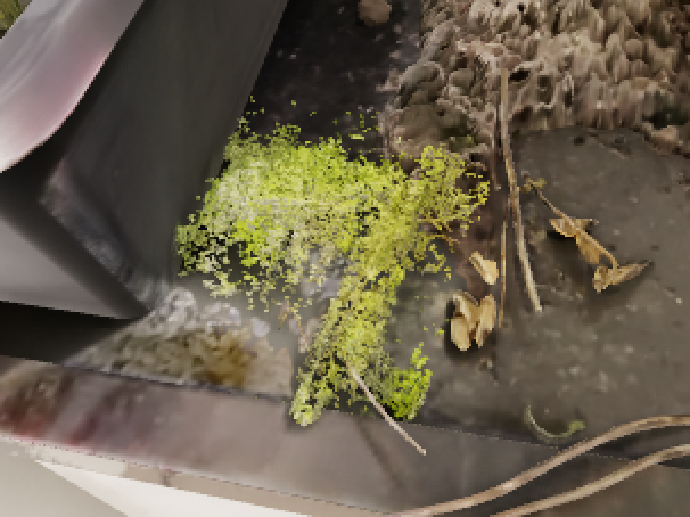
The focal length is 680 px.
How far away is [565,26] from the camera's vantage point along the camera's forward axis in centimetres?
40.7

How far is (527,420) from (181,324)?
184mm

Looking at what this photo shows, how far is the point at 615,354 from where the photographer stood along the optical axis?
33.6 cm

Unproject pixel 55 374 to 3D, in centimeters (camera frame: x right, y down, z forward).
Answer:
(-14.3, 5.6, 34.7)

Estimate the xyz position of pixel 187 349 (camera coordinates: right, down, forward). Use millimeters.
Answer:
(-83, 47, 367)

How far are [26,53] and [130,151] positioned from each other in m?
0.104

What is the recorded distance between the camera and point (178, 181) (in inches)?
14.21

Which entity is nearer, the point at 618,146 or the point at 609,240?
the point at 609,240

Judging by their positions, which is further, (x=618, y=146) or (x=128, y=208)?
(x=618, y=146)

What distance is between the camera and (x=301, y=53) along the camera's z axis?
47.8cm

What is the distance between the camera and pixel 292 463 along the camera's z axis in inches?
12.17

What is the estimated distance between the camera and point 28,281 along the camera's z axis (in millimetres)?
337

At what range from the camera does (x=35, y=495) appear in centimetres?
61.3

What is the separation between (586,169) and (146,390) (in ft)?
0.878

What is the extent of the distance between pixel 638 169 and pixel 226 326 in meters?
0.248

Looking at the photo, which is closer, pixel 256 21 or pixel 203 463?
pixel 203 463

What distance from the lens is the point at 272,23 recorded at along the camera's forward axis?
475 mm
